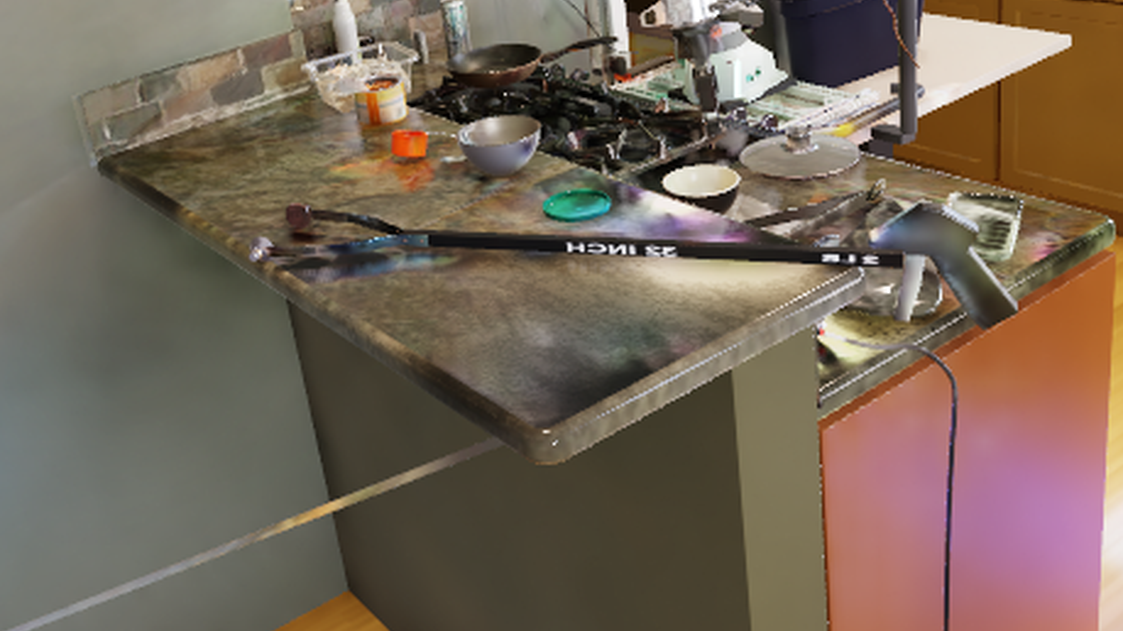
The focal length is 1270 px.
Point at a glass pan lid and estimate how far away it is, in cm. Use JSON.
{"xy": [823, 157], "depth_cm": 205.6}
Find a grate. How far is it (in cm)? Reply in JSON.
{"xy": [566, 145], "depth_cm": 226.6}
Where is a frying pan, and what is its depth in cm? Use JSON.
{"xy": [505, 59], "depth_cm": 267.8}
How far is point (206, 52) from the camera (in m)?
2.224
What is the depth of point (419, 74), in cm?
291.2
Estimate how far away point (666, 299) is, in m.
1.402
